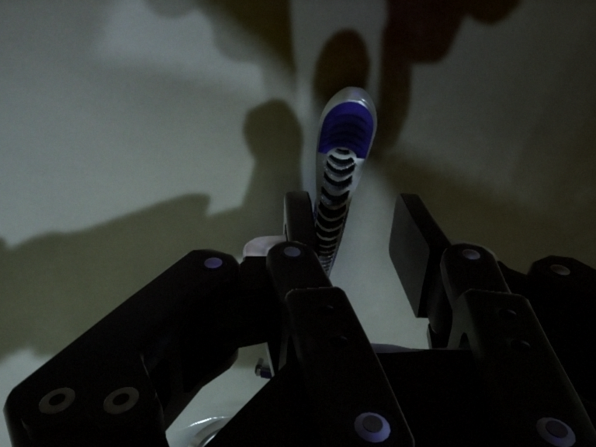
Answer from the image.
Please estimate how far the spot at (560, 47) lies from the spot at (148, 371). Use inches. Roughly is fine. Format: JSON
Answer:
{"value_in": 5}
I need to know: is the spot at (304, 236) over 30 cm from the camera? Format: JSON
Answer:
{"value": false}
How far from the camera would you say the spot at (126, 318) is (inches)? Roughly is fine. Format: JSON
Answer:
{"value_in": 4}
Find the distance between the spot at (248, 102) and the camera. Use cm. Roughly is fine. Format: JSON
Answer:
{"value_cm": 17}
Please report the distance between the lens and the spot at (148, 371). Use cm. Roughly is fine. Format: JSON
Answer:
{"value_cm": 10}
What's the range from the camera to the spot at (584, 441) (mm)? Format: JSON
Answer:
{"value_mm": 75}
